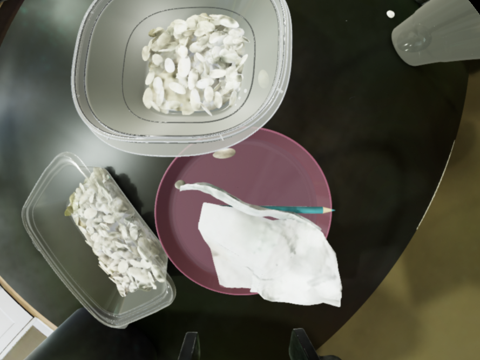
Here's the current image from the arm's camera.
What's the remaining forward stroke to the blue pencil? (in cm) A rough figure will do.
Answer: 10
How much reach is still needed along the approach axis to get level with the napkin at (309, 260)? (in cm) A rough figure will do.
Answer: 9
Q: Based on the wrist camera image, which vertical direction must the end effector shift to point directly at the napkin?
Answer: up
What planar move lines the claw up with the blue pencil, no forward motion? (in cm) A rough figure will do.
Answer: right 5, then up 7
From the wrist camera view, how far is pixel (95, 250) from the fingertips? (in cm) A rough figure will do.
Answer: 21
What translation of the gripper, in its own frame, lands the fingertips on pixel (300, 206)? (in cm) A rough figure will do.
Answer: right 6, then up 7, then forward 10
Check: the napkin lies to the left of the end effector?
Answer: Nope
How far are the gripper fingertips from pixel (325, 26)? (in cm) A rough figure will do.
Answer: 31
